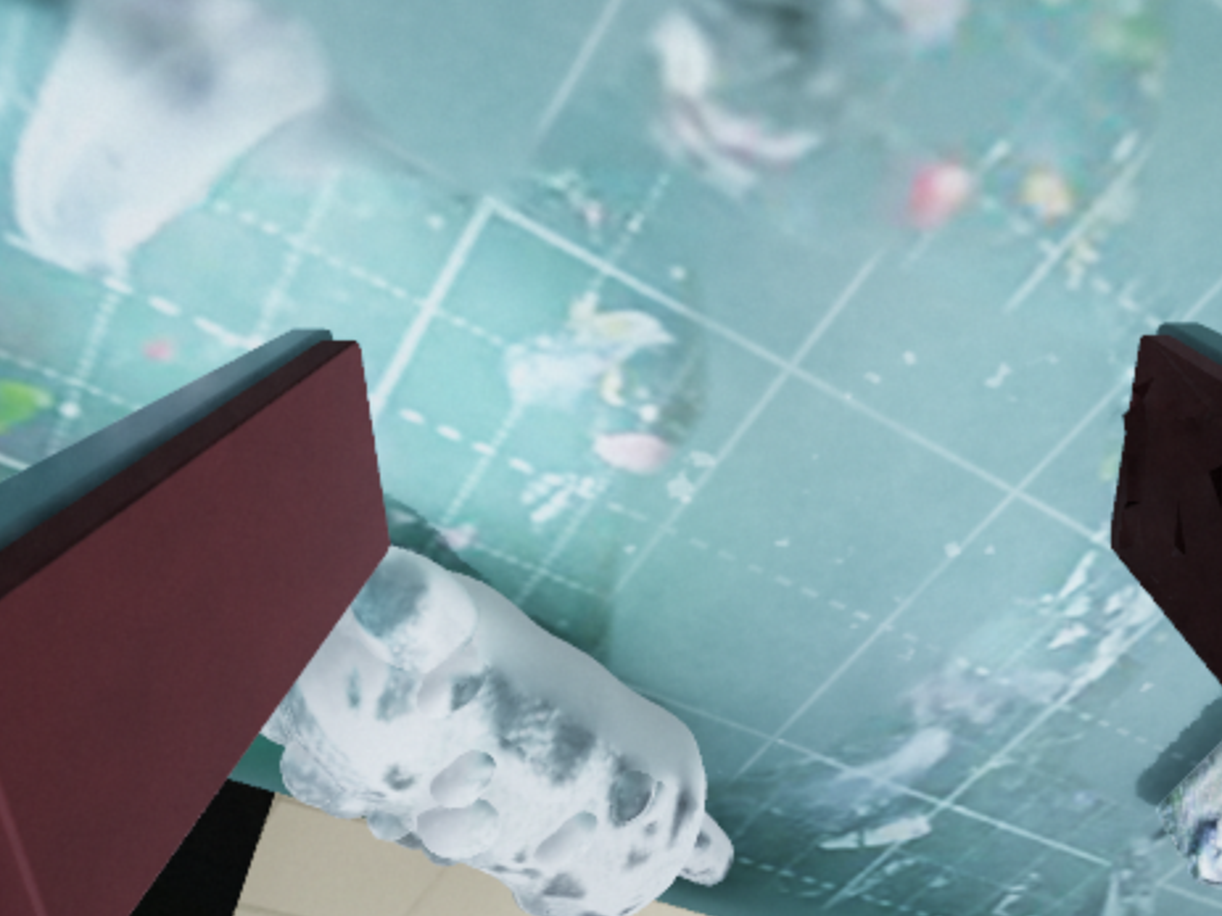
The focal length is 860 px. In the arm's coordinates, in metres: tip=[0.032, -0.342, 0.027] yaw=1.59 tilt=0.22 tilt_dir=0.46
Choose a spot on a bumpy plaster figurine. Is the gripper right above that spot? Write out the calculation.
Bumpy plaster figurine: at (428, 648)
Where the gripper would land: (704, 240)
Gap right in the image ≈ -0.045 m
Gap up in the image ≈ -0.057 m
Image right, in the arm's axes = (cos(yaw), sin(yaw)) = (cos(1.59), sin(1.59)) = (-0.019, 1.000)
Image up, in the arm's axes = (-sin(yaw), cos(yaw)) = (-1.000, -0.019)
Move = gap right × image right + gap up × image up = -0.045 × (-0.019, 1.000) + (-0.057) × (-1.000, -0.019) = (0.058, -0.044) m
Goal = tip + move = (0.032, -0.342) + (0.058, -0.044) = (0.090, -0.386) m
Length of the move = √(0.058² + (-0.044)²) = 0.073 m
Lined up (within 0.02 m)? 0.073 ≥ 0.02, so no
